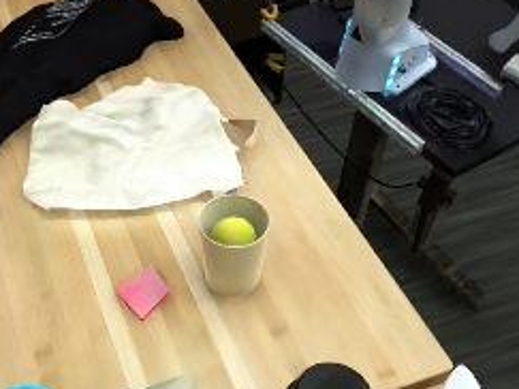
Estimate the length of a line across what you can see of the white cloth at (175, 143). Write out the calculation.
Actual span ≈ 38.4 cm
Edges: (32, 143), (255, 143)
Apparent span = 255 − 32 = 223 px
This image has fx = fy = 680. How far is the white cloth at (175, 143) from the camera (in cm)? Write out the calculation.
Distance from the camera = focal length × actual span ÷ apparent span = 680 × 38.4 ÷ 223 = 117.1 cm
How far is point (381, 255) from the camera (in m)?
2.369
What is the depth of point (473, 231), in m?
2.439
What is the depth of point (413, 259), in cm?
235.6
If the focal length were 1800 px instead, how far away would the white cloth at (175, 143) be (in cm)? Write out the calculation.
Distance from the camera = focal length × actual span ÷ apparent span = 1800 × 38.4 ÷ 223 = 310.0 cm
